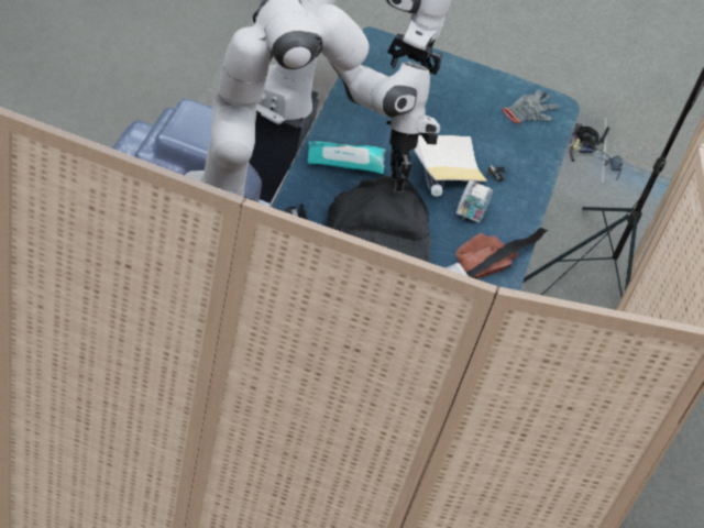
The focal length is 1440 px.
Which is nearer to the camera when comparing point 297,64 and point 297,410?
point 297,410

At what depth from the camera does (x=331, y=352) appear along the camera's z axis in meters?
2.831

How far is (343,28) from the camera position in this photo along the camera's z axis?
11.278 ft

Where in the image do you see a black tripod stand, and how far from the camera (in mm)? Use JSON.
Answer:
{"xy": [631, 217], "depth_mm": 4825}

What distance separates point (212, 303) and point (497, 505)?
0.778 metres

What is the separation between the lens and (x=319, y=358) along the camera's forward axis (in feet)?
9.365

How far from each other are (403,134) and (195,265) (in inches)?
45.44

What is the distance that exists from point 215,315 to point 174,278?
10.8 cm

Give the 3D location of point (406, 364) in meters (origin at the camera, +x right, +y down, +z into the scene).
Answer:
(0.106, 0.195, 2.790)

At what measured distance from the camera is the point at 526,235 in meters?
4.046

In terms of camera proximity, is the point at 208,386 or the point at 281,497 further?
the point at 281,497

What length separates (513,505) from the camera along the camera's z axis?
3.072 m

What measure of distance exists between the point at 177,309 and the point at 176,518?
74.5 centimetres

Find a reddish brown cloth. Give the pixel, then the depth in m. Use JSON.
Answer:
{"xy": [476, 255], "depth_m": 3.935}

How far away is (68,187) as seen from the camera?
8.965 ft

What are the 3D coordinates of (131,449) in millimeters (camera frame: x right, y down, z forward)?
(-505, 425, 3295)

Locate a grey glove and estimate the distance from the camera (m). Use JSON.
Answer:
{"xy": [527, 108], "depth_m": 4.389}

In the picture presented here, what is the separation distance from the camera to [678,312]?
9.523ft

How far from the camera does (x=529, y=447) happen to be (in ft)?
9.552

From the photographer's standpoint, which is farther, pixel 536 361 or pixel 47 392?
pixel 47 392
